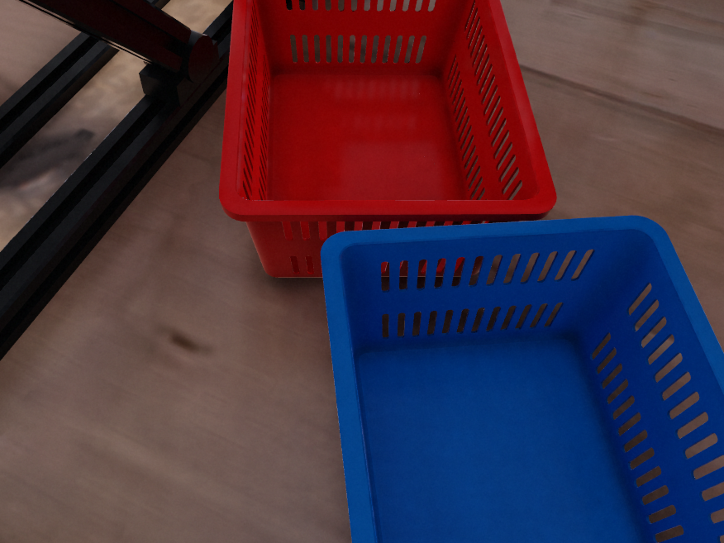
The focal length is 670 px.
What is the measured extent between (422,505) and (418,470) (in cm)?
1.2

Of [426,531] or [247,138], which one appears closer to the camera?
[426,531]

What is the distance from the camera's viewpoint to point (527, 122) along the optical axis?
25.4 cm

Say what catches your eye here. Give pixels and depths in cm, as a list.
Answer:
- blue basket (456, 448): 24.2 cm

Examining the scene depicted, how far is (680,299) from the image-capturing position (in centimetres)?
21.4

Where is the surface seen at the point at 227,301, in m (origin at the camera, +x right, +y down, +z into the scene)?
(-0.055, 0.012, 0.273)

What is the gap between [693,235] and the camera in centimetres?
31.1

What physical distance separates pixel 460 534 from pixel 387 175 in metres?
0.16

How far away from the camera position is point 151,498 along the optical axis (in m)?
0.23

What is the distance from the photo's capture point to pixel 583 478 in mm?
240

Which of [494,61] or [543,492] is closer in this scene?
[543,492]

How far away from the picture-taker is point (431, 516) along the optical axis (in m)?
0.23

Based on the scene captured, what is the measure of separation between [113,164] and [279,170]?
0.242 feet

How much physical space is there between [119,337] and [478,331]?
141 mm

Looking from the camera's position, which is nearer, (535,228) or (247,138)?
(535,228)

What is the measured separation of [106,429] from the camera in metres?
0.24

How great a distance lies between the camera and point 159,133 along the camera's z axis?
0.975 feet

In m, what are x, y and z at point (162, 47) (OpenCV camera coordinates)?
(-0.083, -0.093, 0.274)
